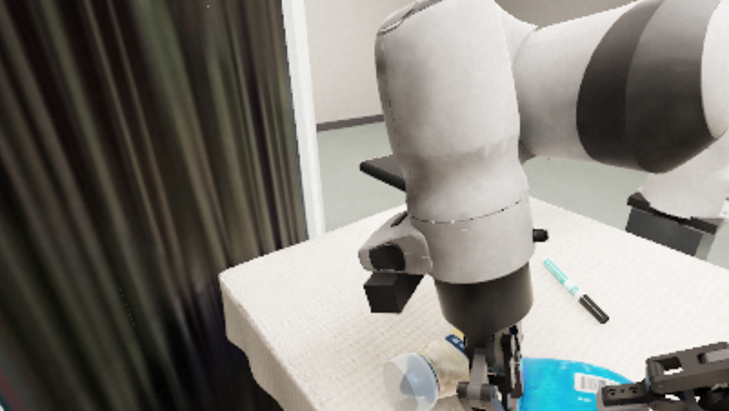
(1) Could you work out the distance between the point at (x=717, y=388) and the point at (x=486, y=111) (inches)?
Solution: Roughly 10.4 in.
(2) Which lies at the greater depth: the point at (x=486, y=111) or the point at (x=651, y=190)?
Solution: The point at (x=651, y=190) is deeper.
(3) What's farther from the viewpoint: the point at (x=717, y=388) or the point at (x=691, y=195)?
Solution: My answer is the point at (x=691, y=195).
(4) Find the distance between the point at (x=479, y=80) and the camera. I need it in inches.
Solution: Roughly 8.0 in.
(5) the depth at the point at (x=682, y=188) (inches)?
Solution: Roughly 25.5 in from the viewpoint.
(6) Give the 3D distance separating the point at (x=651, y=190) and the point at (x=479, y=80). I need it in inches.
Solution: Somewhere around 29.6 in.
(7) what is distance of the point at (x=455, y=280) to the camera
I need it in inches.
Solution: Around 9.7 in.
